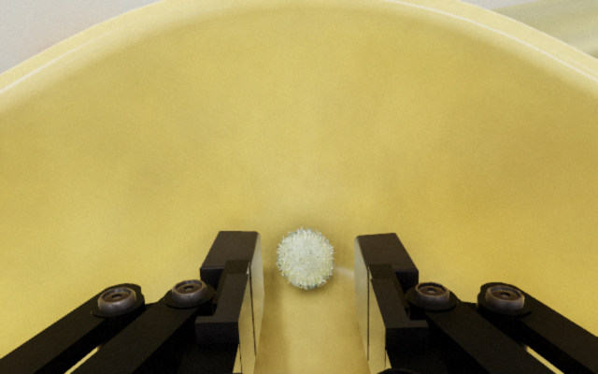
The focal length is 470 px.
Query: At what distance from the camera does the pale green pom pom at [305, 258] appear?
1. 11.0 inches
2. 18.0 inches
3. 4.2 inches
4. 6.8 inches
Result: 3
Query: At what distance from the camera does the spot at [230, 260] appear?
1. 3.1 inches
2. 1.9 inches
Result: 1
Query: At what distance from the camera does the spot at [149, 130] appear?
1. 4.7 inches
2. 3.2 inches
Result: 2
